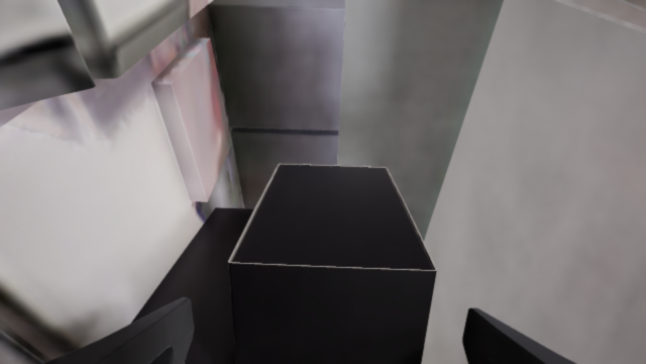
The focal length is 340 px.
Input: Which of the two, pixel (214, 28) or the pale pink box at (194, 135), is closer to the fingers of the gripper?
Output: the pale pink box at (194, 135)
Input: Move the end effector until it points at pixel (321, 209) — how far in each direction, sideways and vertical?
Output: 0.3 centimetres to the left, then 2.5 centimetres up
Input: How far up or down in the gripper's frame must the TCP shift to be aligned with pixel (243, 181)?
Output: 2.6 centimetres down
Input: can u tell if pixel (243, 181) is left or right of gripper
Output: left
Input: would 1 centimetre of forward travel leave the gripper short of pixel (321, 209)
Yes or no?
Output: yes
